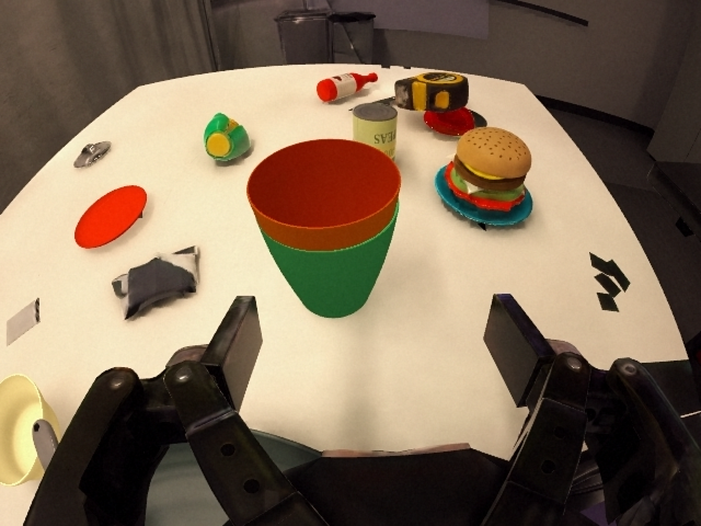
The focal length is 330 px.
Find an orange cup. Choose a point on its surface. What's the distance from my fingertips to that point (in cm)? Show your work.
Where the fingertips would meet: pixel (374, 300), depth ≈ 12.8 cm
Orange cup: pixel (340, 189), depth ≈ 20.8 cm
Ahead = object depth − fingertip depth = 20.8 − 12.8 = 8.0 cm
Right of the fingertips ≈ -1.6 cm
Down from the fingertips ≈ -6.2 cm
Total distance = √(ahead² + right² + down²) = √(8.0² + (-1.6)² + (-6.2)²) = 10.2 cm
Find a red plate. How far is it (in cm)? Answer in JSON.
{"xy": [122, 207], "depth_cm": 29.6}
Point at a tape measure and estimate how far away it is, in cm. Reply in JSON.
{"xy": [436, 98], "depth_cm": 33.9}
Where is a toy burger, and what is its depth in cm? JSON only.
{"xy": [493, 183], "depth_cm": 25.2}
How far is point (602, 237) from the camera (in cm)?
26.7
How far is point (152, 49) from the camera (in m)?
1.117
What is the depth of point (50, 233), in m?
0.284
